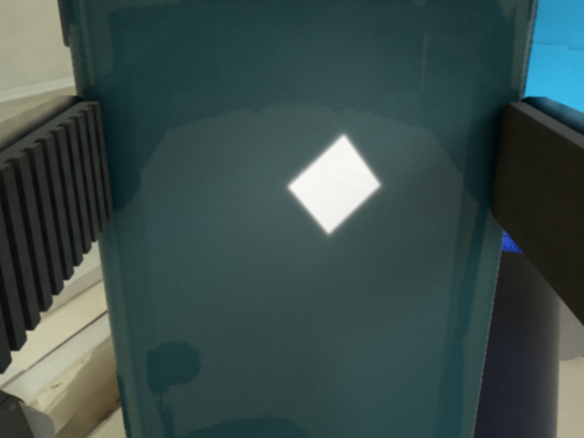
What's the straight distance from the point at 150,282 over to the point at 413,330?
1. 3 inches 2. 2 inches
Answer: 2
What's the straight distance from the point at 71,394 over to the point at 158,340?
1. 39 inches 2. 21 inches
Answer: 1
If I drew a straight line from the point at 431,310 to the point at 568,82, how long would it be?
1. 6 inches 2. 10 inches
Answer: 2
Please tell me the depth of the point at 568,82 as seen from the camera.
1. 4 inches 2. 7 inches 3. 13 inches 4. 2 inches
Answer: 3
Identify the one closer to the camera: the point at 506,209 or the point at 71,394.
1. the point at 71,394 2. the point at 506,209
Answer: 2
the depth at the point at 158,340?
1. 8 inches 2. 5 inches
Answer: 2
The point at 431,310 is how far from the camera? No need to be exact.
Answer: 5 inches
